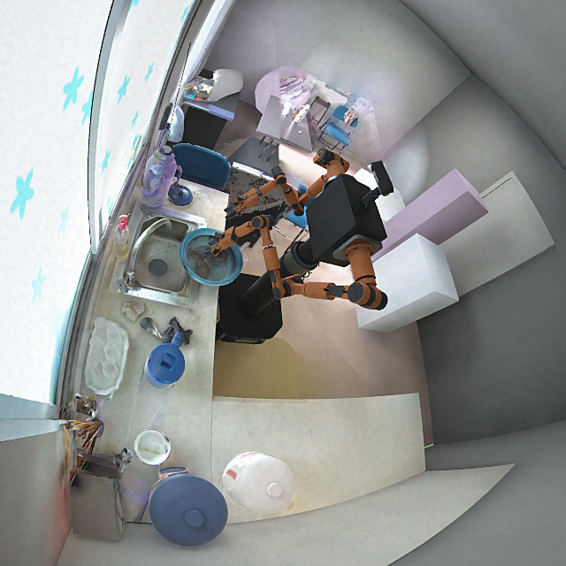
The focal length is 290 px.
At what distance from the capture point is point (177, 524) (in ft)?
2.111

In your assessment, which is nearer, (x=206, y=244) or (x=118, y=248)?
(x=118, y=248)

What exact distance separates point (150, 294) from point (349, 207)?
94.6 cm

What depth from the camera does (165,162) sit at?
1159 millimetres

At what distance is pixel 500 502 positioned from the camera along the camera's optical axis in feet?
2.207

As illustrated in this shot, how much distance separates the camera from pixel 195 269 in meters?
1.373

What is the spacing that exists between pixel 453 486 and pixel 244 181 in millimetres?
2267

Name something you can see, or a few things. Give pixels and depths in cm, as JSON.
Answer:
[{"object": "white container", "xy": [263, 480], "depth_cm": 88.7}, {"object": "dark blue lidded pot", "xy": [201, 522], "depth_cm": 66.3}, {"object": "tall blue jug", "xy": [168, 357], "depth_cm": 92.9}, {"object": "blue plastic basin", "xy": [217, 277], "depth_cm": 142.1}]

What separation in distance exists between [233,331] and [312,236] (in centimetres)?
87.7

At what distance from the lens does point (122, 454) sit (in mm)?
793

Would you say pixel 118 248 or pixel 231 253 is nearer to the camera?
pixel 118 248

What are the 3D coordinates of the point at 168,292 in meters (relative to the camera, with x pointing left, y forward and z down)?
(0.543, 1.286, 0.044)

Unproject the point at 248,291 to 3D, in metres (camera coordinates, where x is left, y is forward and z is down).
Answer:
(0.219, 1.792, 0.053)

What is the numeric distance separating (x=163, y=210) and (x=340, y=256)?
992 millimetres

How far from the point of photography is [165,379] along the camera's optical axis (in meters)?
0.892

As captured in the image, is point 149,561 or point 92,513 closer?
point 149,561

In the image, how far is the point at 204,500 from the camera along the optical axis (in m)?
0.732

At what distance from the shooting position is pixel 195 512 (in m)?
0.673
